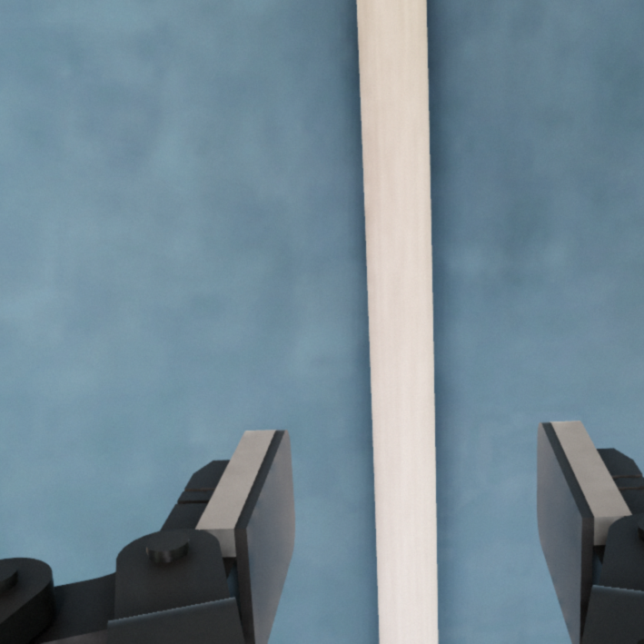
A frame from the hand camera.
**Question:** Estimate the distance between the fingertips and pixel column 418, row 121. Round it.
**Answer:** 0.08 meters

**Question:** How far is the fingertip position from pixel column 408, row 178? Round it.
**Answer:** 0.07 meters

**Question:** Looking at this frame, how far are the fingertips from pixel column 381, row 348? Round it.
**Answer:** 0.06 meters

